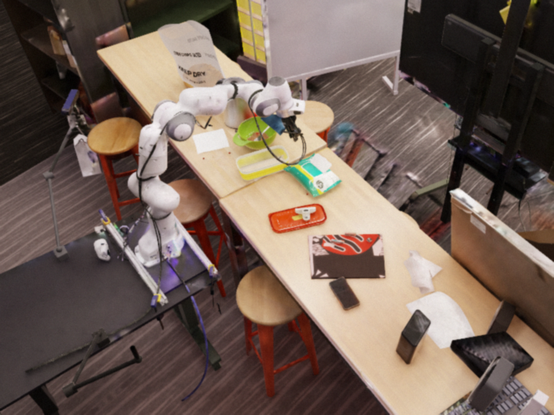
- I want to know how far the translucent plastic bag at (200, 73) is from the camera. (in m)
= 2.95
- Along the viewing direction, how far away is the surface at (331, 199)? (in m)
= 2.49
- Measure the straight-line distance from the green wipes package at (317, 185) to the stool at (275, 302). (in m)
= 0.54
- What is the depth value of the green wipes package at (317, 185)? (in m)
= 2.50
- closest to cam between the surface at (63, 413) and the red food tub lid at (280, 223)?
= red food tub lid at (280, 223)
